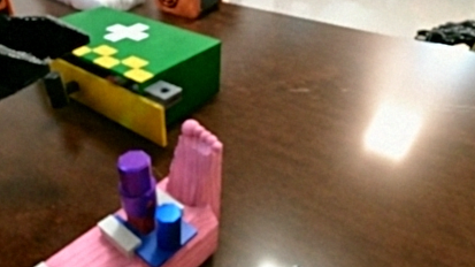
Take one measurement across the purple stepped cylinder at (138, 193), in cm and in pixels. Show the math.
Actual size ≈ 3.2 cm
Edge pixels: (133, 152), (141, 217)
Apparent size = √((141 - 133)² + (217 - 152)²) = 65 px
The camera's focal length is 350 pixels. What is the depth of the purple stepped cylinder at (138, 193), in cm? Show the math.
Distance = focal length × actual size / apparent size = 350 × 3.2 / 65 = 17.2 cm
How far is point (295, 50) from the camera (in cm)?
47.0
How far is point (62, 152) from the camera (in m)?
0.30
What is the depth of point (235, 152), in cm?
30.1
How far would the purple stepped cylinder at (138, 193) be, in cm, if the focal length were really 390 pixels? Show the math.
Distance = focal length × actual size / apparent size = 390 × 3.2 / 65 = 19.2 cm
